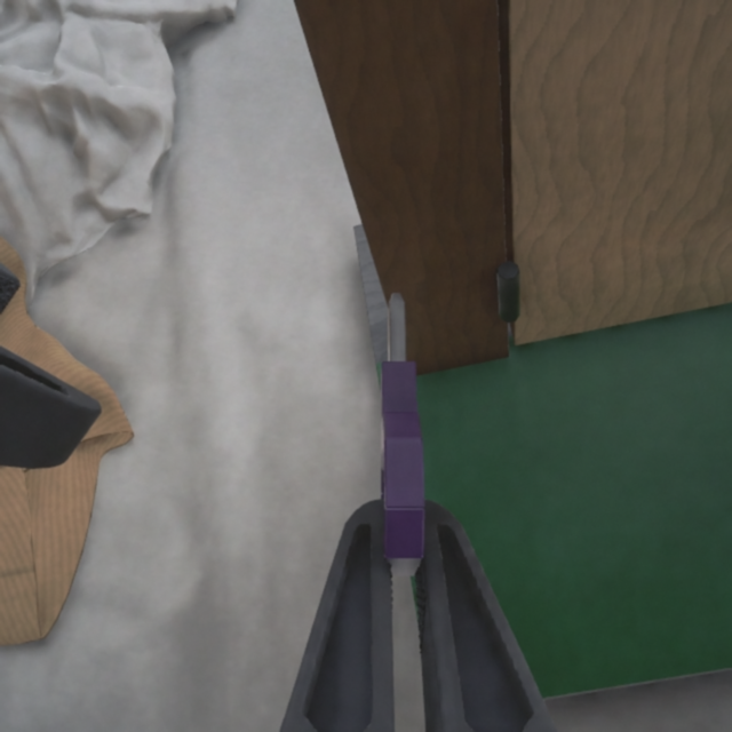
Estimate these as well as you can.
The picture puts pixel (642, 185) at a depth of 203 mm.
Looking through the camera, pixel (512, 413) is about 273 mm away.
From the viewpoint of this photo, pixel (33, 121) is 350 mm away.
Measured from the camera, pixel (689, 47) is 164 mm away.
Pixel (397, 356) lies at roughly 144 mm from the camera.
